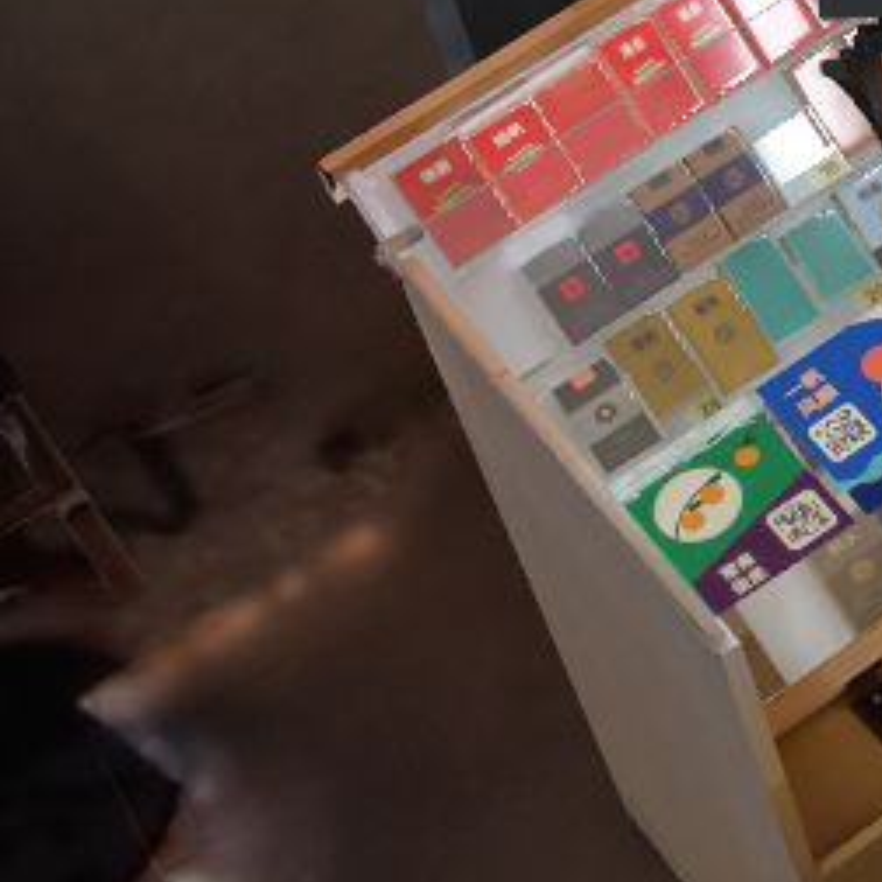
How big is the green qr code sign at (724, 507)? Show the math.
True size ≈ 12.1 cm
Endpoints: (661, 552), (797, 457)
Apparent size = √((797 − 661)² + (552 − 457)²) = 166 px
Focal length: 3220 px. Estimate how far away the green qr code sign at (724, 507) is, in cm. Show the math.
Distance from the camera = focal length × true size ÷ apparent size = 3220 × 12.1 ÷ 166 = 234.7 cm
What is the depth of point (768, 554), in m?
2.285
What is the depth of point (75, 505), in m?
3.288
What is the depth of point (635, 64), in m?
2.663
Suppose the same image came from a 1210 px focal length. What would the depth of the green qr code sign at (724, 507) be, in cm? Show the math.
Distance from the camera = focal length × true size ÷ apparent size = 1210 × 12.1 ÷ 166 = 88.2 cm
